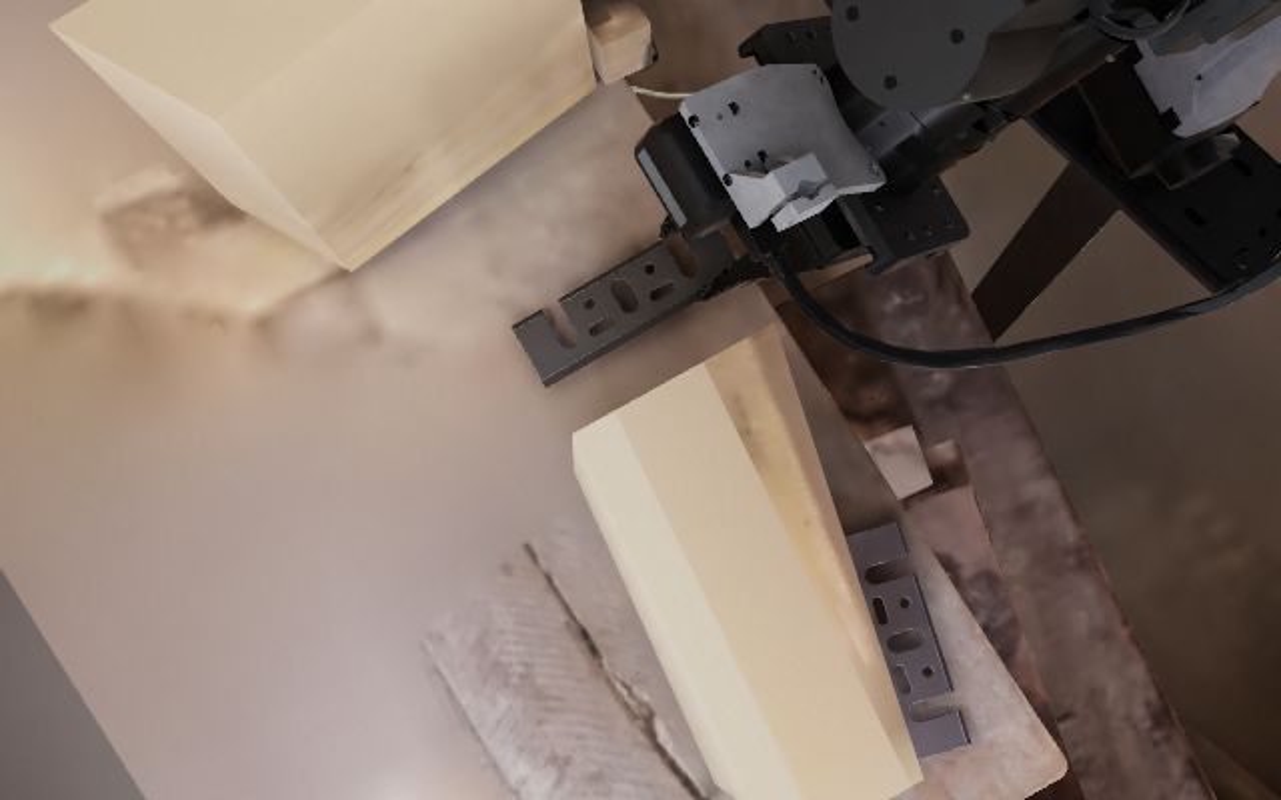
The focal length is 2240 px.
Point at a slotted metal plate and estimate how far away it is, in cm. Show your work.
Location: (551, 369)
Opposite edges: (528, 357), (726, 243)
Size in pixels = √((726 - 528)² + (357 - 243)²) = 228 px
Actual size ≈ 9.3 cm
Distance from the camera = focal length × actual size / size in pixels = 2240 × 9.3 / 228 = 91.4 cm
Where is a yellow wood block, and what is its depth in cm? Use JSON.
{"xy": [763, 583], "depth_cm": 70.1}
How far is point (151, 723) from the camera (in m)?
0.90
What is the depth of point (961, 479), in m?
1.16
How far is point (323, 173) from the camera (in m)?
0.78
